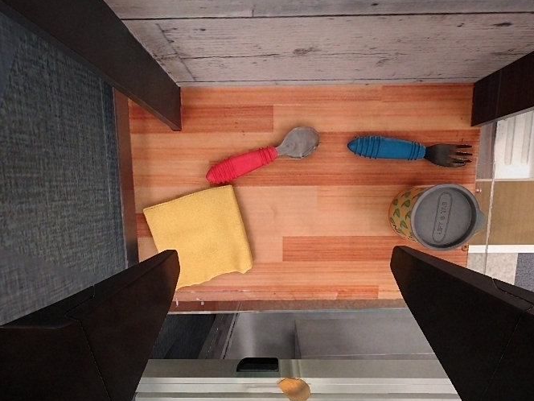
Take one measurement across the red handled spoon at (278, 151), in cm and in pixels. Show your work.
True span ≈ 13.2 cm
Edge pixels: (210, 181), (318, 134)
Span in the image = √((318 - 210)² + (181 - 134)²) = 118 px
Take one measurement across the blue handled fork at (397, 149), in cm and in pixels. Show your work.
True span ≈ 11.9 cm
Edge pixels: (347, 144), (450, 155)
Span in the image = √((450 - 347)² + (155 - 144)²) = 104 px
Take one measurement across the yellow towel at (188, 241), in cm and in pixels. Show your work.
True span ≈ 10.7 cm
Edge pixels: (158, 251), (243, 225)
Span in the image = √((243 - 158)² + (251 - 225)²) = 89 px
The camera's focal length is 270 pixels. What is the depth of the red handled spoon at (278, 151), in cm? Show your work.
Depth = focal length × true span / span in the image = 270 × 13.2 / 118 = 30.2 cm
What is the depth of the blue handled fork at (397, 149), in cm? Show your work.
Depth = focal length × true span / span in the image = 270 × 11.9 / 104 = 30.9 cm
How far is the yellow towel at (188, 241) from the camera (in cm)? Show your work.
Depth = focal length × true span / span in the image = 270 × 10.7 / 89 = 32.5 cm
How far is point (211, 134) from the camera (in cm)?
31.0
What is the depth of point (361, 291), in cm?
33.5
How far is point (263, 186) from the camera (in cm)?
31.8
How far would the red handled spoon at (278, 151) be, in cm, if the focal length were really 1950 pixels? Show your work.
Depth = focal length × true span / span in the image = 1950 × 13.2 / 118 = 218.1 cm
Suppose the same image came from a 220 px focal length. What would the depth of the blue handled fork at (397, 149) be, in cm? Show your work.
Depth = focal length × true span / span in the image = 220 × 11.9 / 104 = 25.2 cm
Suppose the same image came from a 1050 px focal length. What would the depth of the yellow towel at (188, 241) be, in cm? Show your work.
Depth = focal length × true span / span in the image = 1050 × 10.7 / 89 = 126.2 cm
